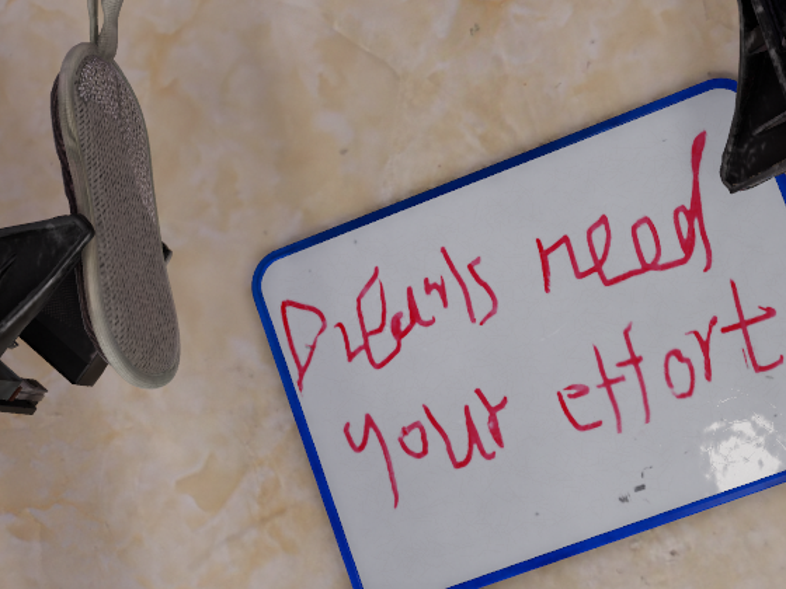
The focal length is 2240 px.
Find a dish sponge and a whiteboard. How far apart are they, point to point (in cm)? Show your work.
Dish sponge: at (82, 140), depth ≈ 97.9 cm
Whiteboard: at (520, 319), depth ≈ 122.5 cm
Offset in the image plane ≈ 22.8 cm
Depth offset = 122.5 - 97.9 = 24.6 cm
Distance = √(offset in the image plane² + depth offset²) = √(22.8² + 24.6²) = 33.5 cm
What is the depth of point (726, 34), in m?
1.210
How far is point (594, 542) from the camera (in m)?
1.205
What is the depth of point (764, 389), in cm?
118.7
